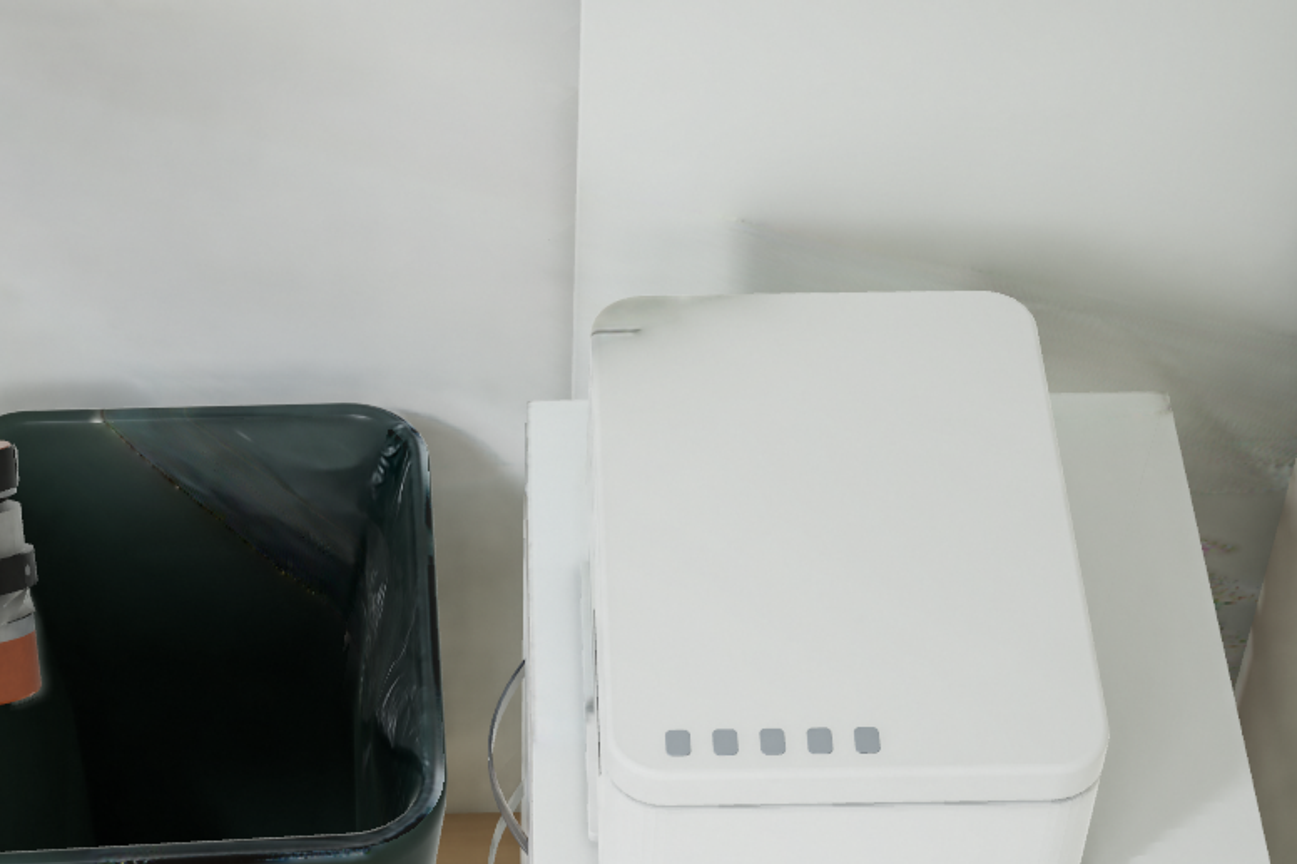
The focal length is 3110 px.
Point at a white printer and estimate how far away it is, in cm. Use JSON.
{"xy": [856, 478], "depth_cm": 199.1}
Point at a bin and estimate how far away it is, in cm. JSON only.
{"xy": [286, 702], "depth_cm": 262.7}
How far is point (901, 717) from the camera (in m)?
1.856
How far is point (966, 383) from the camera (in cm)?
205.0
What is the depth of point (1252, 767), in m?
2.504
